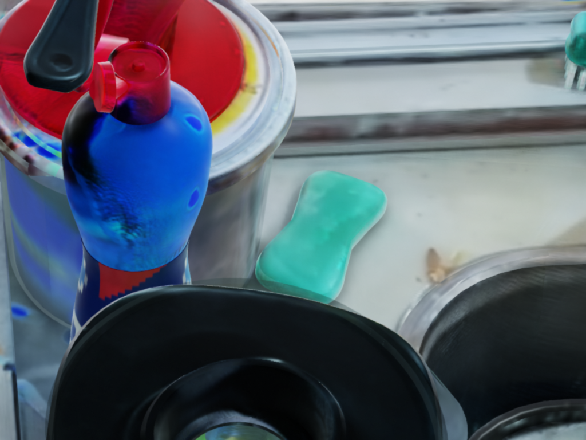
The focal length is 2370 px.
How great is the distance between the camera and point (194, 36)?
120.5 cm

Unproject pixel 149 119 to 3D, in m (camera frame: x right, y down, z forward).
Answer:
(-0.063, -0.044, 1.043)

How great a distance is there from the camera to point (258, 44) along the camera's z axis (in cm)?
121.3

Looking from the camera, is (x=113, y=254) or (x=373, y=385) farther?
(x=113, y=254)

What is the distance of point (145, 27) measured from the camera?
3.741 feet

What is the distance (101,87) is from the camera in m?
1.007

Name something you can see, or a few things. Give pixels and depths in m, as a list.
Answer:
- blue cleaner bottle (138, 192): 1.048 m
- teal hourglass-shaped block (297, 254): 1.285 m
- blender jug (444, 415): 0.927 m

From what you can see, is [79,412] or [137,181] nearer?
[79,412]

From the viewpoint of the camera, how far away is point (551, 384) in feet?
4.490

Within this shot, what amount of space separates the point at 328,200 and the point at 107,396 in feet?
1.440

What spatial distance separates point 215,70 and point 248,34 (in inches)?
1.48

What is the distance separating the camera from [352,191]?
4.327 feet

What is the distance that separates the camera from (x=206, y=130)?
106.4 cm

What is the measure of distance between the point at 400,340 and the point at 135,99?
0.186 metres

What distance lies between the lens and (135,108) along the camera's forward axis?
1.037m

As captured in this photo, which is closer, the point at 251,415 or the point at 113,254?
the point at 251,415

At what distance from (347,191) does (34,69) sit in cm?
36.5

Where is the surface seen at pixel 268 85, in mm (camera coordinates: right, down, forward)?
(-12, -68, 1194)
